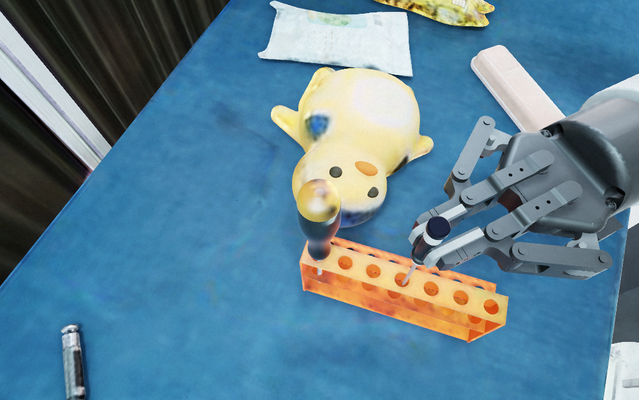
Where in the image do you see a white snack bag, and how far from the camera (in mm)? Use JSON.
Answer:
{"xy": [389, 42], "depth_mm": 567}

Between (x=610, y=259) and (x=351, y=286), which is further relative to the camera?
(x=351, y=286)

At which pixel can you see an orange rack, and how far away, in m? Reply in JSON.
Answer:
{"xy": [460, 300], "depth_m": 0.379}

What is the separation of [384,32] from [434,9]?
3.60 inches

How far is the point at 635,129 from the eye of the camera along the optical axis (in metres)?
0.263

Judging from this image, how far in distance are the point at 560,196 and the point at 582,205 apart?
0.019 m

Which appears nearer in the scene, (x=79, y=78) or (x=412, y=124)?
(x=412, y=124)

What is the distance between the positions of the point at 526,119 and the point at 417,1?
23.4 centimetres

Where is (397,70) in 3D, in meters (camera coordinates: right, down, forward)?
(0.104, -0.173, 0.554)

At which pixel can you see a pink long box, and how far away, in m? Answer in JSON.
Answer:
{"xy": [529, 109], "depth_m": 0.510}

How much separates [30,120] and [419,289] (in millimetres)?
530

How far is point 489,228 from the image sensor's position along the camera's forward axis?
26.1 centimetres

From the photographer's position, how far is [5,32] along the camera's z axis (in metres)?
0.460

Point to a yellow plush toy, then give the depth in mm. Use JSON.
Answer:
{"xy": [362, 130], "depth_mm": 425}

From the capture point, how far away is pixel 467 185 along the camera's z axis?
0.280 metres

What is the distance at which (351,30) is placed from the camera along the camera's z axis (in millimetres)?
563

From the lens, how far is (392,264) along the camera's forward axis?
13.88 inches

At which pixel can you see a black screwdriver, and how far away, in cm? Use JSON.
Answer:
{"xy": [314, 207], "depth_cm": 25.3}

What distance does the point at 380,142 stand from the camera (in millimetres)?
426

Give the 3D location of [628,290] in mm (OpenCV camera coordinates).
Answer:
(500, 147, 671)

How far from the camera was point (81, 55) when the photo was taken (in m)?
0.580

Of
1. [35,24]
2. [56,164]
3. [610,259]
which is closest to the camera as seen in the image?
[610,259]
